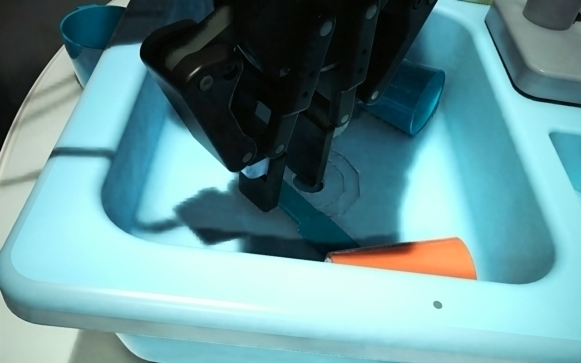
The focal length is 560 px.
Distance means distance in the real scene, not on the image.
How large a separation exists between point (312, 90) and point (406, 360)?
101 mm

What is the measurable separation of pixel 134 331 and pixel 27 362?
0.11 metres

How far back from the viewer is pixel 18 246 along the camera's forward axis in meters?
0.17

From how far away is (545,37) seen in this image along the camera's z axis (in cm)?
28.6

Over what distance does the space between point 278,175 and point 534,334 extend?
0.395ft

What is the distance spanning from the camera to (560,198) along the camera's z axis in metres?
0.22

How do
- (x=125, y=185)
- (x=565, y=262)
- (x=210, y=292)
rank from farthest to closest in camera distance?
(x=125, y=185), (x=565, y=262), (x=210, y=292)

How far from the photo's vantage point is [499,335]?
171 mm

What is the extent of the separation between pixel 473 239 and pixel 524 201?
4.3 cm

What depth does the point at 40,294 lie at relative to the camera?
0.524 feet

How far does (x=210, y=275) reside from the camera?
0.560ft

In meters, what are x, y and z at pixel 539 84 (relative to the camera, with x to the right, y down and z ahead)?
(0.118, -0.046, 0.264)

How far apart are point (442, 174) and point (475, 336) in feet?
0.49

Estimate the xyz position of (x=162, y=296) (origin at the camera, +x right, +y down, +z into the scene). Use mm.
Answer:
(-38, 34, 163)

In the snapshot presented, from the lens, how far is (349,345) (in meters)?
0.17

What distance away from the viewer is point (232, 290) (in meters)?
0.17

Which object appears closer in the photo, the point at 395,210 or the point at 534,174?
the point at 534,174

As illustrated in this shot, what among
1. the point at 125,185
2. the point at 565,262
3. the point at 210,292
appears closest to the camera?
the point at 210,292

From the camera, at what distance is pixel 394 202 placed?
0.29m

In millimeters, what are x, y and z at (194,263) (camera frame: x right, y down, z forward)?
(-30, 26, 173)

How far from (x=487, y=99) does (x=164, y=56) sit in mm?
176

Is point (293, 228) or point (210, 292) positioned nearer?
point (210, 292)

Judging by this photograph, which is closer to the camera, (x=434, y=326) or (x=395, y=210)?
(x=434, y=326)
